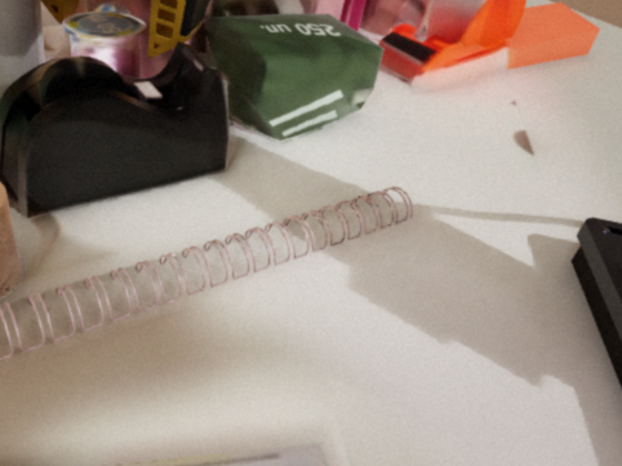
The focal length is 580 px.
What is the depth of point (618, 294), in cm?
28.4
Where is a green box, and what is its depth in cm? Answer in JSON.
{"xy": [296, 67], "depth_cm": 39.2}
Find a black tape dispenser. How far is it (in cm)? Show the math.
Pixel: (107, 136)
Endpoints: (95, 58), (127, 194)
Span in pixels = sqrt((127 - 95)**2 + (194 - 58)**2) = 140 px
Physical span ~ 7.6 cm
Distance from the camera = focal length * physical span / span in pixels = 580 * 7.6 / 140 = 31.5 cm
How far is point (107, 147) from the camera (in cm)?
30.9
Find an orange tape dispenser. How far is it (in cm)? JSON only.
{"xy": [457, 34], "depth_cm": 54.7}
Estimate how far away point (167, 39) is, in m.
0.362
